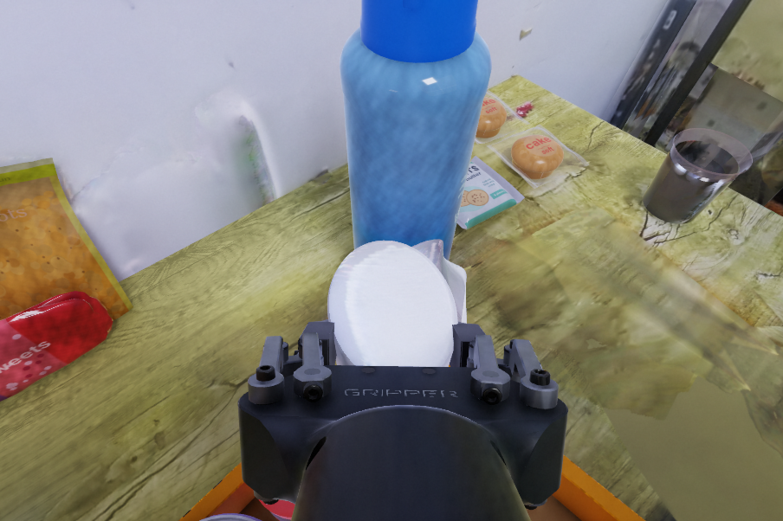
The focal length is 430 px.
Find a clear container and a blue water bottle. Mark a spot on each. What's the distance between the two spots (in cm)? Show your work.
Clear container: at (689, 190), depth ≈ 48.0 cm
Blue water bottle: at (395, 195), depth ≈ 34.1 cm
Offset in the image plane ≈ 33.7 cm
Depth offset = 48.0 - 34.1 = 13.9 cm
Distance = √(offset in the image plane² + depth offset²) = √(33.7² + 13.9²) = 36.5 cm
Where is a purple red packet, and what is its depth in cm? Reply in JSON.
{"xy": [63, 337], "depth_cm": 39.8}
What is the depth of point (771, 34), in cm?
76.6
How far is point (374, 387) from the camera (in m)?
0.131
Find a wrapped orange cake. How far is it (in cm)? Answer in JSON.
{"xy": [531, 147], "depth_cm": 54.9}
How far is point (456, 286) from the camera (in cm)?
24.4
